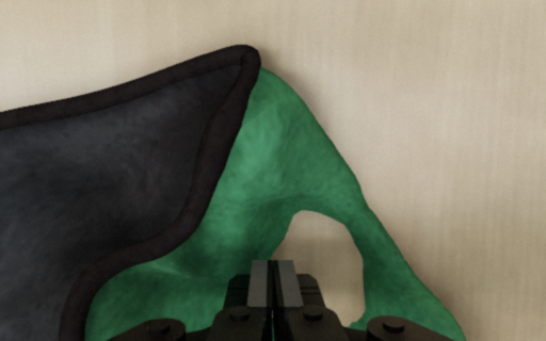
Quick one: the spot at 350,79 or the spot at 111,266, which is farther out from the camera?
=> the spot at 350,79
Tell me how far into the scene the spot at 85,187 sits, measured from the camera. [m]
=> 0.156 m
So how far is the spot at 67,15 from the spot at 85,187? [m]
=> 0.061 m
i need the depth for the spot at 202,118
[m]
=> 0.147 m
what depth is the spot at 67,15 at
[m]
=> 0.159 m
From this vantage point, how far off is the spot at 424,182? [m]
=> 0.169 m
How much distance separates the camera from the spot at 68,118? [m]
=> 0.155 m
